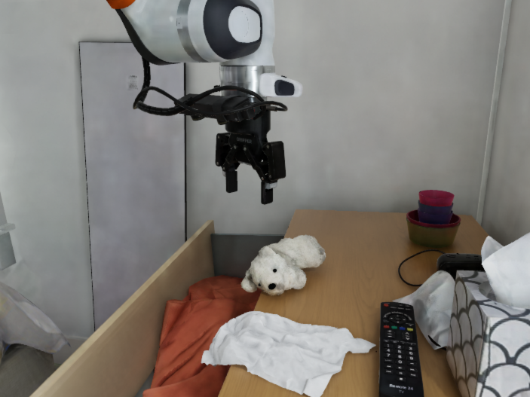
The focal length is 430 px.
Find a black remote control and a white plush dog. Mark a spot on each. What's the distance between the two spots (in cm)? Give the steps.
Black remote control: pixel (399, 326), depth ≈ 61.4 cm
White plush dog: pixel (285, 268), depth ≈ 75.9 cm
Difference across the image ≈ 17.0 cm
Depth difference = 75.9 - 61.4 = 14.5 cm
Straight-line distance = √(difference across the image² + depth difference²) = √(17.0² + 14.5²) = 22.3 cm
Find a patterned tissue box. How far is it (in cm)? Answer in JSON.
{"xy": [498, 363], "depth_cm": 45.4}
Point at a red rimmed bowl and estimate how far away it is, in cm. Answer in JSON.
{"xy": [429, 236], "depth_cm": 95.1}
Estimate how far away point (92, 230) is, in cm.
143.8
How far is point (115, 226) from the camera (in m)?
1.417
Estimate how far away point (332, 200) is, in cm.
132.2
